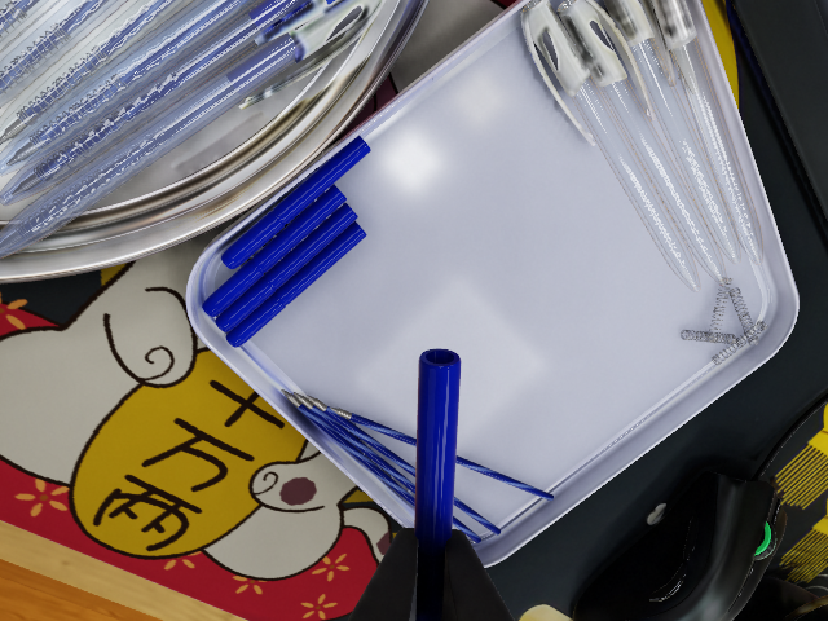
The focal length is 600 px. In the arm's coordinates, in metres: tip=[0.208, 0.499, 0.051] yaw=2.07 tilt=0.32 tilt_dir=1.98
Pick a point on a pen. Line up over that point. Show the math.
Pen: at (225, 87)
Where the gripper would land: (329, 307)
Gap right in the picture ≈ -0.027 m
Gap up in the picture ≈ 0.070 m
Picture right, in the arm's axes = (cos(yaw), sin(yaw)) = (cos(2.07), sin(2.07)) = (-0.479, 0.878)
Picture up, in the arm's axes = (-sin(yaw), cos(yaw)) = (-0.878, -0.479)
Move = gap right · picture right + gap up · picture up = -0.027 · (-0.479, 0.878) + 0.070 · (-0.878, -0.479) = (-0.049, -0.057) m
New position = tip + move = (0.208, 0.499) + (-0.049, -0.057) = (0.159, 0.442) m
Distance to move = √((-0.049)² + (-0.057)²) = 0.075 m
Already lined up (within 0.02 m)? 0.075 ≥ 0.02, so no
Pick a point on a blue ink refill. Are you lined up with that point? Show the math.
Blue ink refill: at (331, 422)
Where the gripper would land: (329, 307)
Gap right in the picture ≈ -0.002 m
Gap up in the picture ≈ -0.045 m
Picture right, in the arm's axes = (cos(yaw), sin(yaw)) = (cos(2.07), sin(2.07)) = (-0.479, 0.878)
Picture up, in the arm's axes = (-sin(yaw), cos(yaw)) = (-0.878, -0.479)
Move = gap right · picture right + gap up · picture up = -0.002 · (-0.479, 0.878) + (-0.045) · (-0.878, -0.479) = (0.040, 0.020) m
New position = tip + move = (0.208, 0.499) + (0.040, 0.020) = (0.248, 0.519) m
Distance to move = √(0.040² + 0.020²) = 0.045 m
Lined up (within 0.02 m)? 0.045 ≥ 0.02, so no
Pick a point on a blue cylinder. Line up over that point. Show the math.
Blue cylinder: at (263, 286)
Where the gripper would land: (329, 307)
Gap right in the picture ≈ -0.021 m
Gap up in the picture ≈ 0.011 m
Picture right, in the arm's axes = (cos(yaw), sin(yaw)) = (cos(2.07), sin(2.07)) = (-0.479, 0.878)
Picture up, in the arm's axes = (-sin(yaw), cos(yaw)) = (-0.878, -0.479)
Move = gap right · picture right + gap up · picture up = -0.021 · (-0.479, 0.878) + 0.011 · (-0.878, -0.479) = (0.000, -0.024) m
New position = tip + move = (0.208, 0.499) + (0.000, -0.024) = (0.208, 0.475) m
Distance to move = √(0.000² + (-0.024)²) = 0.024 m
Already lined up (within 0.02 m)? 0.024 ≥ 0.02, so no
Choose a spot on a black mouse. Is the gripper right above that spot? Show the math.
Black mouse: at (697, 555)
Where the gripper would land: (329, 307)
Gap right in the picture ≈ 0.162 m
Gap up in the picture ≈ -0.132 m
Picture right, in the arm's axes = (cos(yaw), sin(yaw)) = (cos(2.07), sin(2.07)) = (-0.479, 0.878)
Picture up, in the arm's axes = (-sin(yaw), cos(yaw)) = (-0.878, -0.479)
Move = gap right · picture right + gap up · picture up = 0.162 · (-0.479, 0.878) + (-0.132) · (-0.878, -0.479) = (0.038, 0.205) m
New position = tip + move = (0.208, 0.499) + (0.038, 0.205) = (0.246, 0.704) m
Distance to move = √(0.038² + 0.205²) = 0.208 m
Lined up (within 0.02 m)? 0.208 ≥ 0.02, so no
